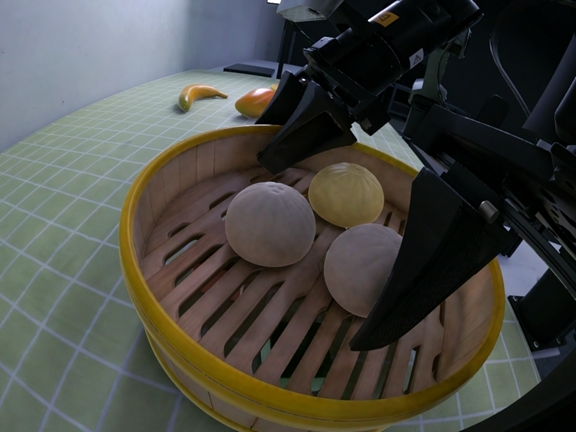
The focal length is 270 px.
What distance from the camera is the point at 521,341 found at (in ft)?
0.60

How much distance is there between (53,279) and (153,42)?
847 millimetres

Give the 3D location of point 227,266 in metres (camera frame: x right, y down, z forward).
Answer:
(-0.039, 0.033, 0.170)

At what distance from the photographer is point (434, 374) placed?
0.11 metres

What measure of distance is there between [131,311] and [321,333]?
13.3 centimetres

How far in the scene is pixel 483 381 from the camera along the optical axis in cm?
14.9

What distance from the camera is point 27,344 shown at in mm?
106

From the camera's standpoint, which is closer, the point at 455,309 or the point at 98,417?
the point at 98,417

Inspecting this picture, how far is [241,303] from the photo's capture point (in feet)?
0.41

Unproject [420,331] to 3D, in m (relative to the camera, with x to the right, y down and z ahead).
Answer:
(0.073, 0.064, 0.126)

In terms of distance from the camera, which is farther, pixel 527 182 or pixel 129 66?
pixel 129 66

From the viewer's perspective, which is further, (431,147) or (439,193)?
(431,147)

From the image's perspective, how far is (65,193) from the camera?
235mm

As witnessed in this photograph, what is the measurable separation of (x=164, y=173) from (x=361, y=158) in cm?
16.5

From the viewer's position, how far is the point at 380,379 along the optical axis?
0.500 feet

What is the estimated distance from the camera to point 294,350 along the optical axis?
0.11 m

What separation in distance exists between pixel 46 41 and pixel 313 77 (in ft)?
1.79
